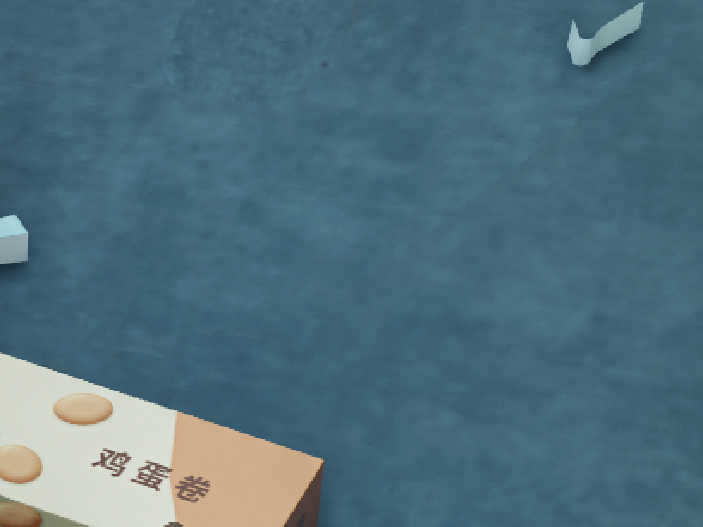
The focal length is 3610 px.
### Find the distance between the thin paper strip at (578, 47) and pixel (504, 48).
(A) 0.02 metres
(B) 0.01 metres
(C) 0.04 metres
(C)

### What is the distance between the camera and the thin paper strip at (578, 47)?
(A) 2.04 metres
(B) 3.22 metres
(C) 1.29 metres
(A)

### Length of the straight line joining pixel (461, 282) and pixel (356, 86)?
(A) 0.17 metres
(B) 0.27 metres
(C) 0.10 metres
(A)

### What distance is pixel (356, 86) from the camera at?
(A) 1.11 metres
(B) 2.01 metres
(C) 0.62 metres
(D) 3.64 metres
(B)

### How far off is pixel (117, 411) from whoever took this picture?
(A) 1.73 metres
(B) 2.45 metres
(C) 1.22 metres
(A)

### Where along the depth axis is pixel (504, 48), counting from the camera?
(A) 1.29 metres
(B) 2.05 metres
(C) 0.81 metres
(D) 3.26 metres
(B)

